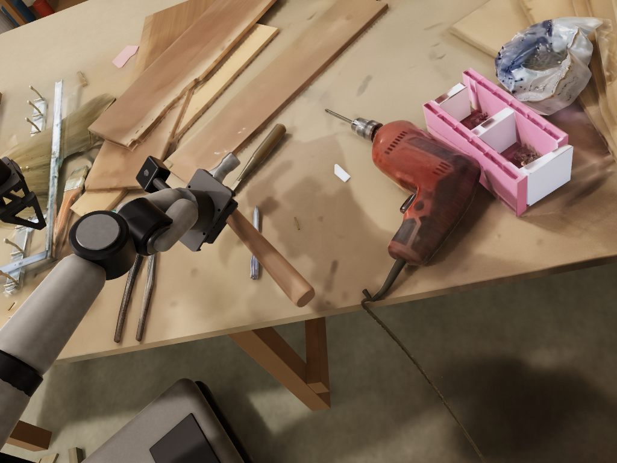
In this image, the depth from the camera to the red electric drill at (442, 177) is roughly 749 mm.
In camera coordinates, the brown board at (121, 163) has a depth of 1099 mm.
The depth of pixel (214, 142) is 1044 mm.
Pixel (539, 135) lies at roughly 740 mm from the camera.
